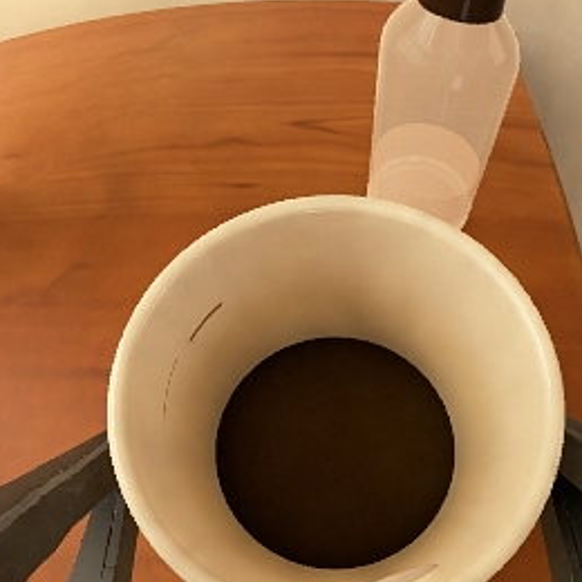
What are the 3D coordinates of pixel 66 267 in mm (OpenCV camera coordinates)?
(-111, -12, 215)

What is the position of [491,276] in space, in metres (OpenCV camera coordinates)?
(0.038, -0.003, 0.085)

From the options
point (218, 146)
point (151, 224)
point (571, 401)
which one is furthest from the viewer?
point (218, 146)

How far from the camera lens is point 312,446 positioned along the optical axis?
13.4 centimetres

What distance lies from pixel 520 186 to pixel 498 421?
164mm

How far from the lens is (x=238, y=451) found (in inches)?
5.31

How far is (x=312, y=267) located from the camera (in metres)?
0.113

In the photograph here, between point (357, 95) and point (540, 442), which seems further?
point (357, 95)

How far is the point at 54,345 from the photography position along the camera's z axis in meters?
0.195

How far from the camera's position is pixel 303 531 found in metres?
0.122

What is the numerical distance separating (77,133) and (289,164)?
14.1cm

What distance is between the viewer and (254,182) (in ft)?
0.753

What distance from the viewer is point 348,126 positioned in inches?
9.62

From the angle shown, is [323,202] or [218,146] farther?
[218,146]

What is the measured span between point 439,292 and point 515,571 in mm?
117

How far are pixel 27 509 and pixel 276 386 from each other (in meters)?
0.093

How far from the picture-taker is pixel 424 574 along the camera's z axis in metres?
0.072

